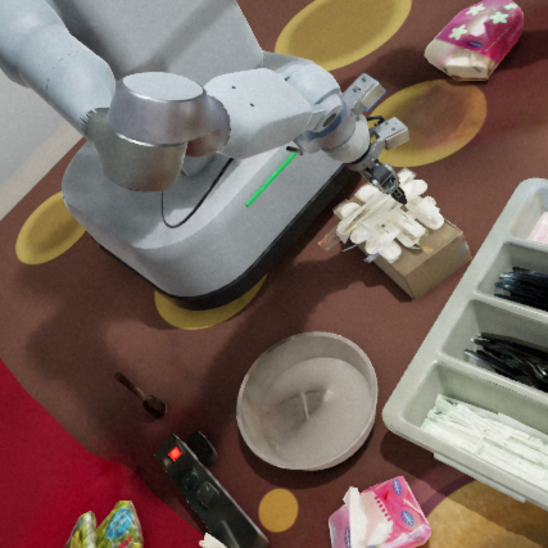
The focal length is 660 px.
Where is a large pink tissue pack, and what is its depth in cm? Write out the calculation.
Location: (481, 39)
Edge pixels: (446, 73), (514, 1)
Apparent span = √((514 - 446)² + (73 - 1)²) = 99 px
True span ≈ 21.0 cm
Depth = focal length · true span / apparent span = 660 · 21.0 / 99 = 140.0 cm
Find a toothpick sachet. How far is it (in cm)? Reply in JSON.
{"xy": [503, 454], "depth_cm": 93.5}
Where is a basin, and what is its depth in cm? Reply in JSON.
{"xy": [324, 422], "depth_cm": 114.2}
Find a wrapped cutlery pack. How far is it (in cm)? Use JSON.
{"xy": [410, 222], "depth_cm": 114.8}
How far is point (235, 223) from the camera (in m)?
1.265
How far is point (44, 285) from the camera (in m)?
1.828
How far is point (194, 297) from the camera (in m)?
1.358
